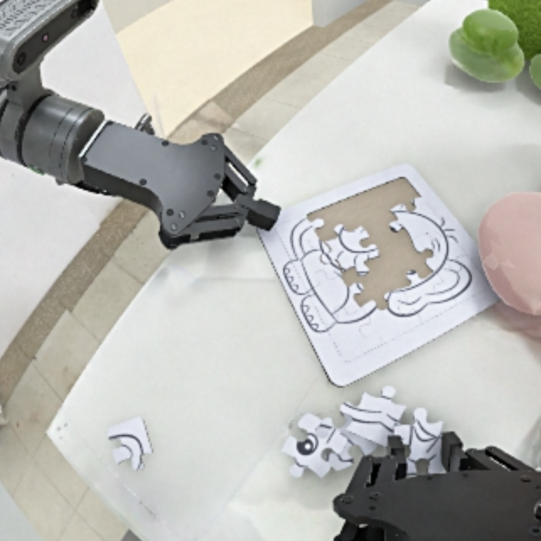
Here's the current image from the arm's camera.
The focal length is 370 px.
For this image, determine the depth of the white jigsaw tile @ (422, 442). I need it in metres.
That's 0.171m.

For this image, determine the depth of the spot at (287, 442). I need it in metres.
That's 0.195m.

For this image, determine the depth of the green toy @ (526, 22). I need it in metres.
That's 0.272m.

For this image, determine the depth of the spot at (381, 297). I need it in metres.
That's 0.228m.

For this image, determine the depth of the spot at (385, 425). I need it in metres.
That's 0.188m.

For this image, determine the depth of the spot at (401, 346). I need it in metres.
That's 0.208m.

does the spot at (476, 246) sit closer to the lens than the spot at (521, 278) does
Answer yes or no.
No.

